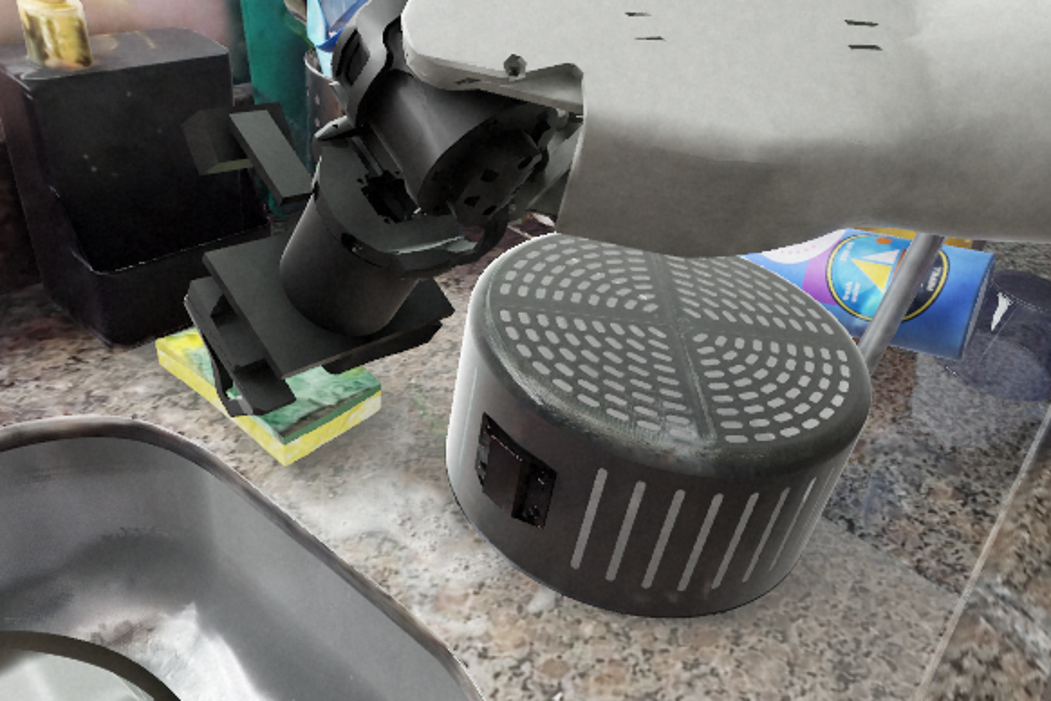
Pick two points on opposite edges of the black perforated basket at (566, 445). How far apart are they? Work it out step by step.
Physical span ≈ 18.4 cm
Edge pixels: (453, 395), (846, 463)
Span in the image = √((846 − 453)² + (463 − 395)²) = 399 px
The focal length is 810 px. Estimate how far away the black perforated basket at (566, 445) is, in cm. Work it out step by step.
Depth = focal length × physical span / span in the image = 810 × 18.4 / 399 = 37.4 cm
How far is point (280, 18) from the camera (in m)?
0.541
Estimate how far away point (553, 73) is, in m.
0.259
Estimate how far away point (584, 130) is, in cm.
26.1
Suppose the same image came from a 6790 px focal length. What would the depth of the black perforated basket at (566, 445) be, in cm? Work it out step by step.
Depth = focal length × physical span / span in the image = 6790 × 18.4 / 399 = 313.1 cm
